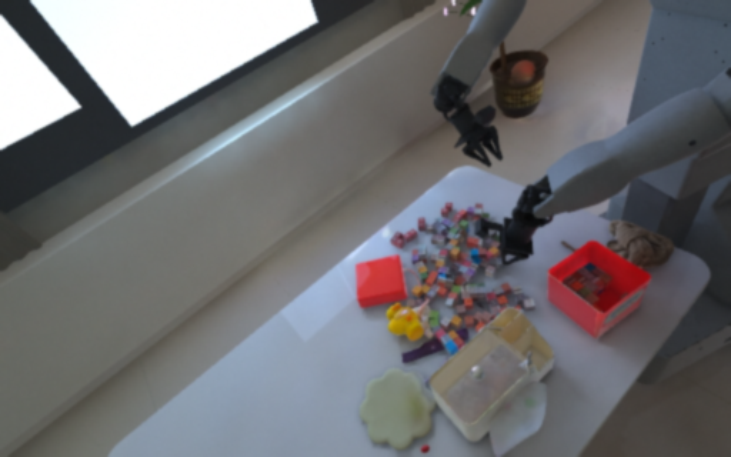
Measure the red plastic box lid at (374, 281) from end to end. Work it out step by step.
True size ≈ 13.2 cm
Edge pixels: (357, 285), (403, 276)
Size in the image = √((403 − 357)² + (285 − 276)²) = 47 px
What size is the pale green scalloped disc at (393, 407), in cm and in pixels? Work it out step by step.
True size ≈ 15.3 cm
Edge pixels: (363, 401), (431, 416)
Size in the image = √((431 − 363)² + (416 − 401)²) = 70 px
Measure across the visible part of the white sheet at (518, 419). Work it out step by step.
True size ≈ 14.1 cm
Edge pixels: (492, 446), (546, 392)
Size in the image = √((546 − 492)² + (446 − 392)²) = 76 px
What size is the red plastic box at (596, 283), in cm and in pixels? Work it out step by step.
True size ≈ 16.9 cm
Edge pixels: (569, 317), (619, 256)
Size in the image = √((619 − 569)² + (317 − 256)²) = 79 px
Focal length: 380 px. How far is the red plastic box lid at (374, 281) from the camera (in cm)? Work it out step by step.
Distance = focal length × true size ÷ size in the image = 380 × 13.2 ÷ 47 = 106.7 cm
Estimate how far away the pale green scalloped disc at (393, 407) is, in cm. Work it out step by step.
Distance = focal length × true size ÷ size in the image = 380 × 15.3 ÷ 70 = 83.1 cm
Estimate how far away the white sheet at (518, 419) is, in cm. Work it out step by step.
Distance = focal length × true size ÷ size in the image = 380 × 14.1 ÷ 76 = 70.5 cm
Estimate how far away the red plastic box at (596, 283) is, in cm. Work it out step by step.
Distance = focal length × true size ÷ size in the image = 380 × 16.9 ÷ 79 = 81.3 cm
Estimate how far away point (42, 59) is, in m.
1.300
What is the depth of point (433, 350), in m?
0.900
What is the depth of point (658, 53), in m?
0.759
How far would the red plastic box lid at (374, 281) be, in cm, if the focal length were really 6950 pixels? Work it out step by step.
Distance = focal length × true size ÷ size in the image = 6950 × 13.2 ÷ 47 = 1951.9 cm
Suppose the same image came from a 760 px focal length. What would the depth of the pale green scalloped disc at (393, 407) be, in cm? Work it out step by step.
Distance = focal length × true size ÷ size in the image = 760 × 15.3 ÷ 70 = 166.1 cm
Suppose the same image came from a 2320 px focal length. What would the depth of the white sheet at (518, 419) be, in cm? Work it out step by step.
Distance = focal length × true size ÷ size in the image = 2320 × 14.1 ÷ 76 = 430.4 cm
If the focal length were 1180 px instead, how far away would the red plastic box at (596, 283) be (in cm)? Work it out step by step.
Distance = focal length × true size ÷ size in the image = 1180 × 16.9 ÷ 79 = 252.4 cm
